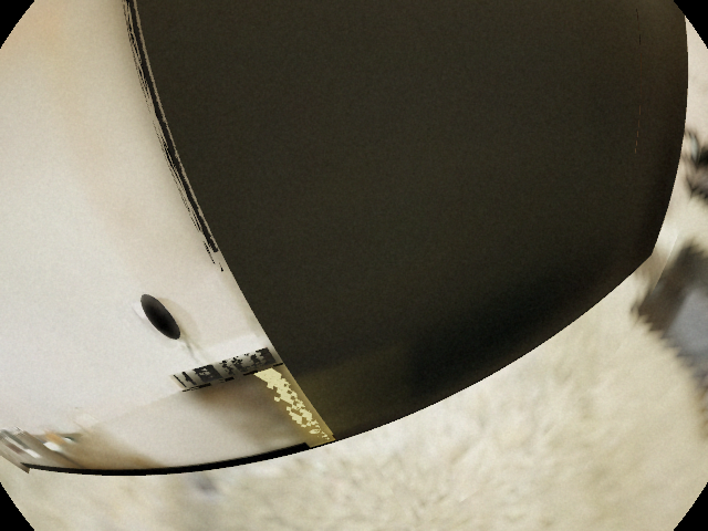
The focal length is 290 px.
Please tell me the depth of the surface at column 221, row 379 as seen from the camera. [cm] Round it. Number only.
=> 104
